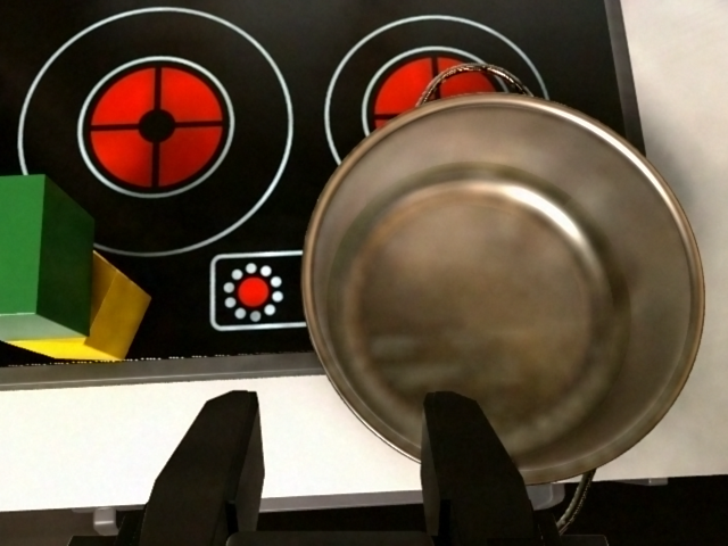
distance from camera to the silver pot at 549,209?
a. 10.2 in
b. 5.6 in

a

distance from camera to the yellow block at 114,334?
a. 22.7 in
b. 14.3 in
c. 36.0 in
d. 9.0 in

d

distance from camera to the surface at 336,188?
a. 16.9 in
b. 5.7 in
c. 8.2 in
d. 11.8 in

c

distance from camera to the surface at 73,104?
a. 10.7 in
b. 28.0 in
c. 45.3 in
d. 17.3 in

a

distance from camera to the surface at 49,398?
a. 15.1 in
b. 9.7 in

b

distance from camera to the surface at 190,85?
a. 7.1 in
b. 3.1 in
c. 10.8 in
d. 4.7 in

c

